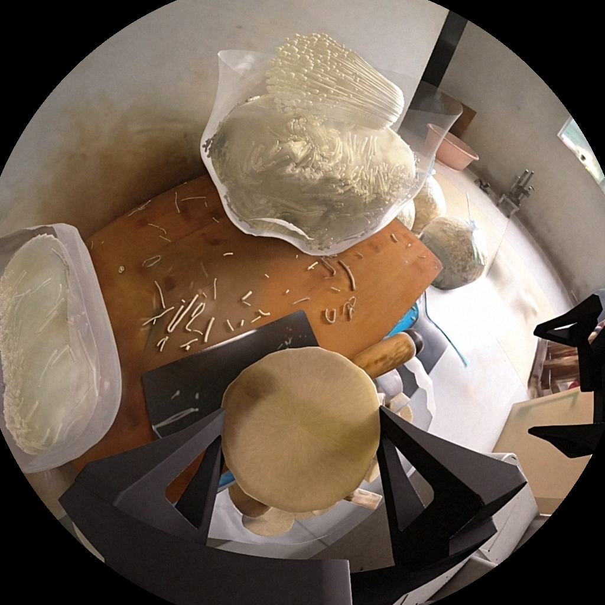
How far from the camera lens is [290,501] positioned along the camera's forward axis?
71 mm

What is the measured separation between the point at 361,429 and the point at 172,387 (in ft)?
0.540

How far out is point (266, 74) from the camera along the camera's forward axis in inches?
4.99

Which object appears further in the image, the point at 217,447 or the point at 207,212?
the point at 207,212

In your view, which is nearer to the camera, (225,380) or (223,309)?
(225,380)

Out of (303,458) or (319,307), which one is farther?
(319,307)

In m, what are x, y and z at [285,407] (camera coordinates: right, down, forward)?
(-0.008, 0.049, 0.098)

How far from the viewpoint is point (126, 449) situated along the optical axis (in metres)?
0.133

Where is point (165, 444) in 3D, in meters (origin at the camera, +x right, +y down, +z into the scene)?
(-0.046, 0.047, 0.055)

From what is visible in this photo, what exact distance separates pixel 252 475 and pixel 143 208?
0.351m

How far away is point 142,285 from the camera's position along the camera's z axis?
0.207 m

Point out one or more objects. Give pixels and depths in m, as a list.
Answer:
- round beige slice (293, 459): 0.083 m
- large clear plastic bag (314, 191): 0.172 m

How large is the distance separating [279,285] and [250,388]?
144mm

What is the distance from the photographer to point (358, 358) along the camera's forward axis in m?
0.197

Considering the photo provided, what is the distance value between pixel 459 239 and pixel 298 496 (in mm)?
668

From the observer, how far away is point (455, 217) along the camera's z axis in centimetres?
54.5

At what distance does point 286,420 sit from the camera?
94 millimetres

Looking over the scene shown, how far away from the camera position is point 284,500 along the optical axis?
7.1 cm
